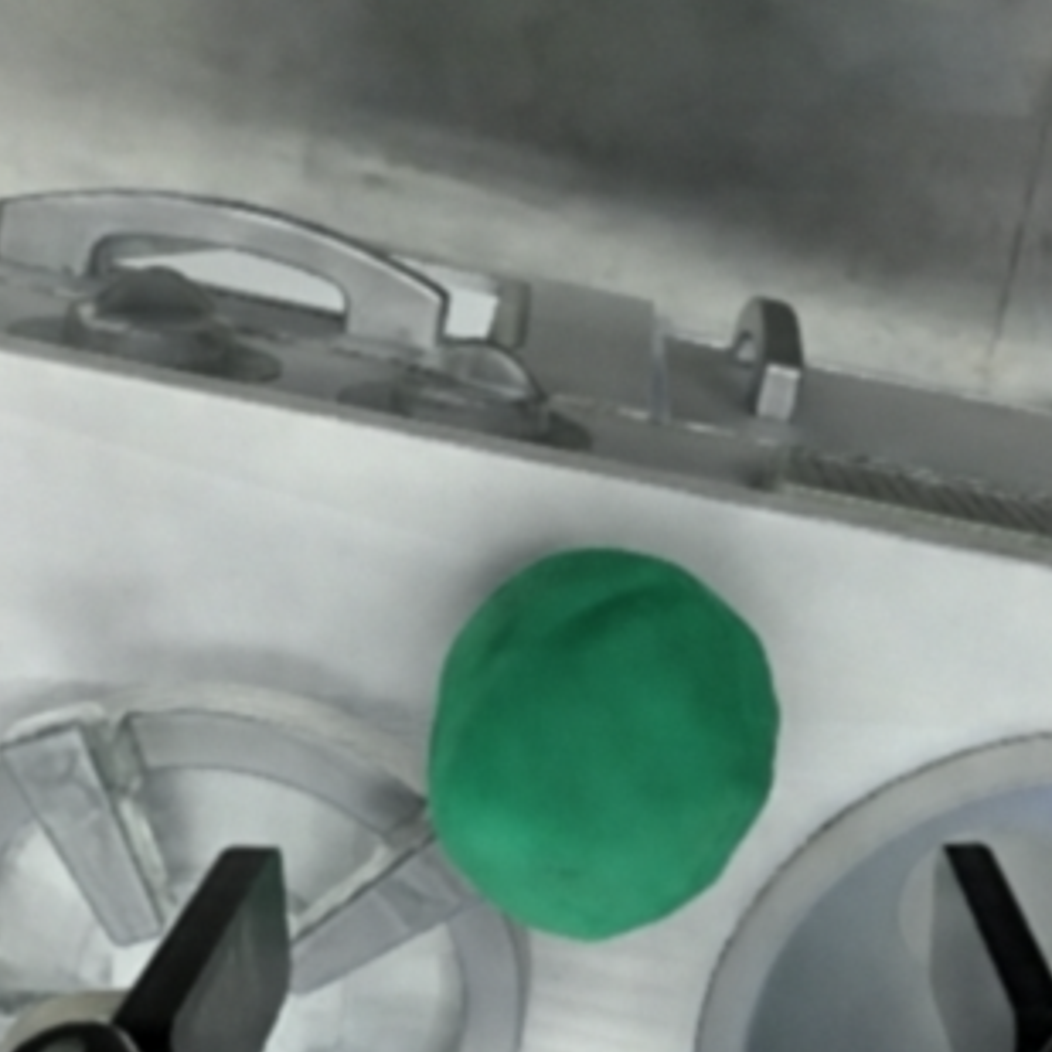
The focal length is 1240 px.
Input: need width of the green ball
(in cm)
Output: Approximately 5.8 cm
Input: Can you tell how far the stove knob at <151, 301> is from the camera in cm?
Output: Approximately 28.2 cm
